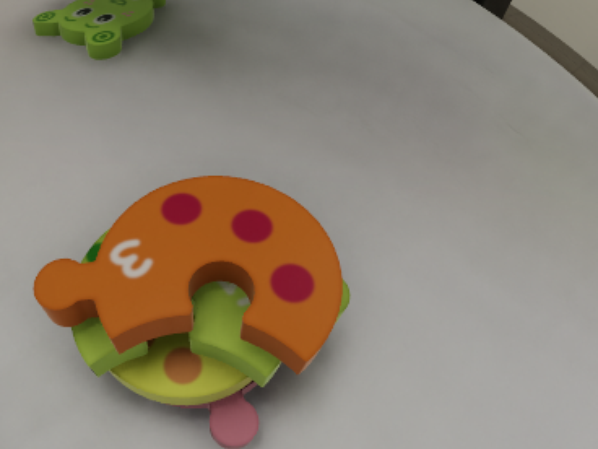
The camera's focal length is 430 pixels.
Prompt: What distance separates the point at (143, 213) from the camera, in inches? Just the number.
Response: 3

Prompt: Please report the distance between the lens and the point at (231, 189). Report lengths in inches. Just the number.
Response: 4

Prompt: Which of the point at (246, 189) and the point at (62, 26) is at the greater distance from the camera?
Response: point at (62, 26)

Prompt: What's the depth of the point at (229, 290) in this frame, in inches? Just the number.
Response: 3

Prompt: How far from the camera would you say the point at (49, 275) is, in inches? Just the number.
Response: 3

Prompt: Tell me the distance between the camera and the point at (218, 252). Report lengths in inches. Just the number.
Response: 3

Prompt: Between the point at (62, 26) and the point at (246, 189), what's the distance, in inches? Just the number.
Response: 6

